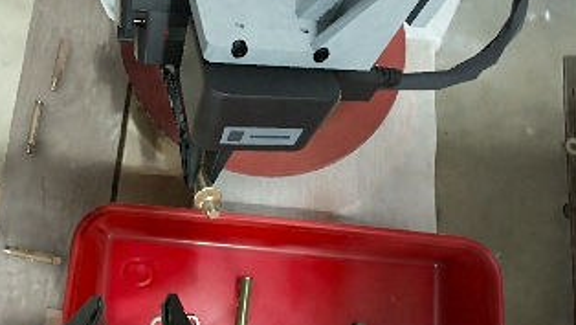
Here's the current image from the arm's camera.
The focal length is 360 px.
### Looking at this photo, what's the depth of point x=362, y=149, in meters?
I'd say 0.365 m.

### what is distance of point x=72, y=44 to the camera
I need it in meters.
About 0.385 m.

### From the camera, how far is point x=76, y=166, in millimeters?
354 mm, roughly.

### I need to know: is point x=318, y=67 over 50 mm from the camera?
yes

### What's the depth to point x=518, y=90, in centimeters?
Somewhere near 58.6 cm.

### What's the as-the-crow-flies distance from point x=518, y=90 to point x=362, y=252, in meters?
The distance is about 0.361 m.

